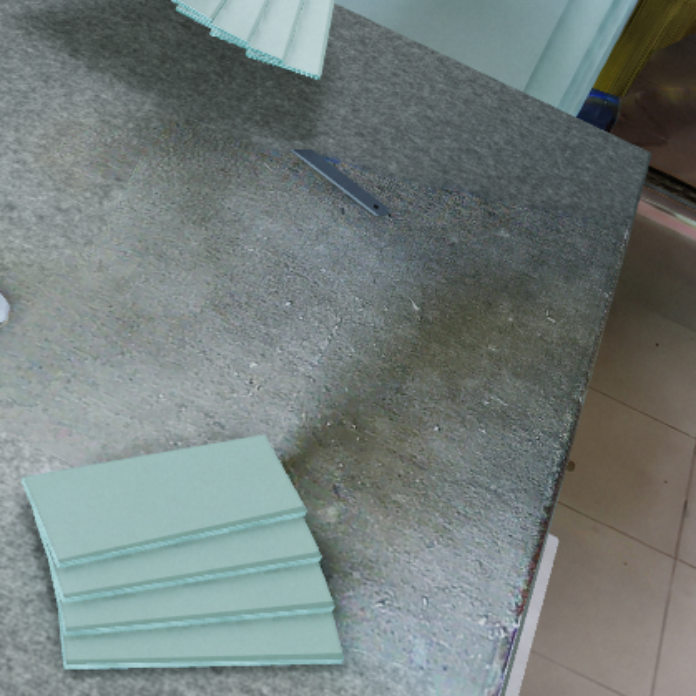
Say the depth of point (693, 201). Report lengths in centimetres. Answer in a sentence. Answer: In camera coordinates, point (693, 201) has a depth of 262.5 centimetres.
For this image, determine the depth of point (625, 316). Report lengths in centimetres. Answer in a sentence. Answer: Seen from the camera, point (625, 316) lies at a depth of 236.2 centimetres.
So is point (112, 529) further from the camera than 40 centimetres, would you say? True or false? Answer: True
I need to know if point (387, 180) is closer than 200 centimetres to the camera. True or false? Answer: True
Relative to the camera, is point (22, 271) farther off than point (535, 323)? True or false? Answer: False
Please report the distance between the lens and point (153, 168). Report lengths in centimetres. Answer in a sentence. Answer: Looking through the camera, point (153, 168) is about 100.4 centimetres away.
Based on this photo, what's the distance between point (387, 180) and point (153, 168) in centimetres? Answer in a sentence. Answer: The straight-line distance between point (387, 180) and point (153, 168) is 20.5 centimetres.
